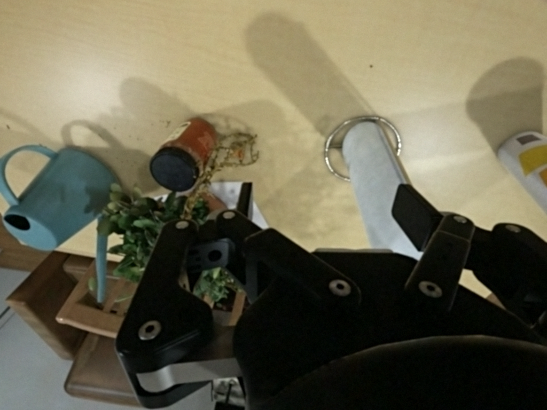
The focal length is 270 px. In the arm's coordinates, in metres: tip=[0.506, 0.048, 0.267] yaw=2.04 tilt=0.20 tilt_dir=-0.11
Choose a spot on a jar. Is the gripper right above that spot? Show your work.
Jar: at (202, 134)
Where the gripper would land: (314, 68)
Error right in the image ~ -0.177 m
Error up in the image ~ -0.099 m
Image right, in the arm's axes = (cos(yaw), sin(yaw)) = (cos(2.04), sin(2.04)) = (-0.452, 0.892)
Image up, in the arm's axes = (-sin(yaw), cos(yaw)) = (-0.892, -0.452)
Move = error right * image right + error up * image up = -0.177 * (-0.452, 0.892) + (-0.099) * (-0.892, -0.452) = (0.168, -0.113) m
New position = tip + move = (0.506, 0.048) + (0.168, -0.113) = (0.674, -0.065) m
Length of the move = sqrt(0.168**2 + (-0.113)**2) = 0.202 m
Lined up (within 0.02 m)? 0.202 >= 0.02, so no
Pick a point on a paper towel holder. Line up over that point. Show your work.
Paper towel holder: at (407, 178)
Where the gripper would land: (314, 68)
Error right in the image ~ 0.114 m
Error up in the image ~ -0.072 m
Image right, in the arm's axes = (cos(yaw), sin(yaw)) = (cos(2.04), sin(2.04)) = (-0.452, 0.892)
Image up, in the arm's axes = (-sin(yaw), cos(yaw)) = (-0.892, -0.452)
Move = error right * image right + error up * image up = 0.114 * (-0.452, 0.892) + (-0.072) * (-0.892, -0.452) = (0.013, 0.134) m
New position = tip + move = (0.506, 0.048) + (0.013, 0.134) = (0.519, 0.182) m
Length of the move = sqrt(0.013**2 + 0.134**2) = 0.135 m
Already lined up (within 0.02 m)? 0.135 >= 0.02, so no
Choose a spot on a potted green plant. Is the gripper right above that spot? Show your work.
Potted green plant: at (136, 228)
Where the gripper would land: (314, 68)
Error right in the image ~ -0.284 m
Error up in the image ~ -0.238 m
Image right, in the arm's axes = (cos(yaw), sin(yaw)) = (cos(2.04), sin(2.04)) = (-0.452, 0.892)
Image up, in the arm's axes = (-sin(yaw), cos(yaw)) = (-0.892, -0.452)
Move = error right * image right + error up * image up = -0.284 * (-0.452, 0.892) + (-0.238) * (-0.892, -0.452) = (0.341, -0.146) m
New position = tip + move = (0.506, 0.048) + (0.341, -0.146) = (0.847, -0.098) m
Length of the move = sqrt(0.341**2 + (-0.146)**2) = 0.371 m
Lined up (within 0.02 m)? 0.371 >= 0.02, so no
